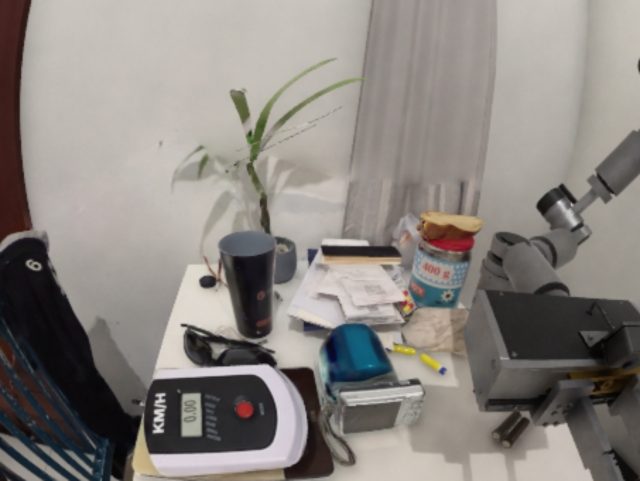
farther from camera (the board eraser located at <386, 255> vs the tall dark cup located at <250, 280>): the board eraser
the board eraser located at <386, 255> → the tall dark cup located at <250, 280> length: 25cm
camera depth of the black sunglasses located at <204, 358>: 37cm
deeper of the surface at <492, 442> and the surface at <245, 109>: the surface at <245, 109>
depth of the surface at <259, 228>: 65cm
